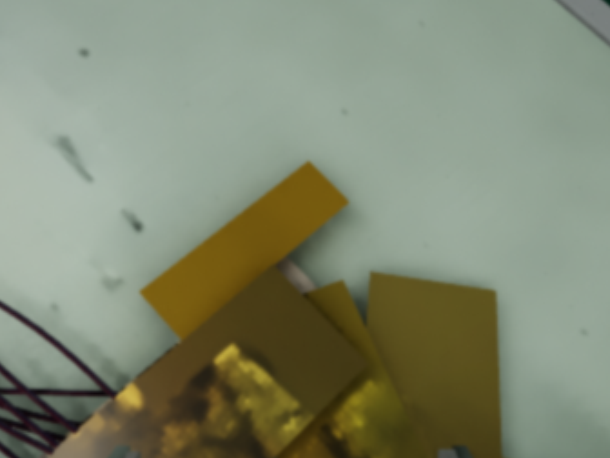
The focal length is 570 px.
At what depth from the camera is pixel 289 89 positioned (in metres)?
0.269

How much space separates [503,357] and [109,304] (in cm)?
16.0

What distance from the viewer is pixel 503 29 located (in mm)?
303

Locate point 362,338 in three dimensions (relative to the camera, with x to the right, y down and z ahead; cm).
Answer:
(2.2, 4.3, 21.6)

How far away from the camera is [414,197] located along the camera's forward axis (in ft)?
0.838

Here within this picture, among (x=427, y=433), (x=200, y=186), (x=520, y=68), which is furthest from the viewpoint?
(x=520, y=68)

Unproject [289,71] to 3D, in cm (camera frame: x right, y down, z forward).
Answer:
(-0.7, -7.3, 27.4)

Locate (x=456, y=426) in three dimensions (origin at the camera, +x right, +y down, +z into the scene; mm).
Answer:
(58, 75, 211)

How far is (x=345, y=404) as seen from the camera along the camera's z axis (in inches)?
8.08

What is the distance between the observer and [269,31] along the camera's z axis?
0.923 ft

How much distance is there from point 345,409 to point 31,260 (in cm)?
13.3

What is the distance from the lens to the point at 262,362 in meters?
0.199

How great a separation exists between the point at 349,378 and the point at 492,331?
0.224ft

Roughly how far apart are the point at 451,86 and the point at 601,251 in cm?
10.6

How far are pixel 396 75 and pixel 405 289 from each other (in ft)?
0.368

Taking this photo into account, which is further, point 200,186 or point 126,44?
point 126,44

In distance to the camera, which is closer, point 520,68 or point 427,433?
point 427,433

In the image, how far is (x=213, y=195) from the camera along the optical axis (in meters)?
0.243

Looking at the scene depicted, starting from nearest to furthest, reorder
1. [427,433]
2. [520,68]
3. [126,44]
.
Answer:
1. [427,433]
2. [126,44]
3. [520,68]

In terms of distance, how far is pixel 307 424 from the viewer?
0.632 feet

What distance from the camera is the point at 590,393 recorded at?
0.229 m

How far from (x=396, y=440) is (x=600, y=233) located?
14.1 centimetres
